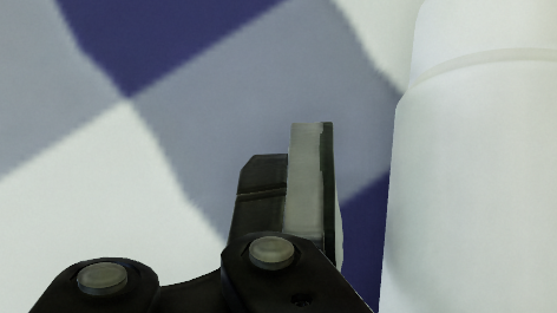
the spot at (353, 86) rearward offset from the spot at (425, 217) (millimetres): 43
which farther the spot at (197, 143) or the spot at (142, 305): spot at (197, 143)
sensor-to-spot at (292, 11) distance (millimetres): 200
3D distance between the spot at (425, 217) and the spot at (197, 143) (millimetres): 55
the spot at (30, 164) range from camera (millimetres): 191
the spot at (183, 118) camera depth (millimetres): 194
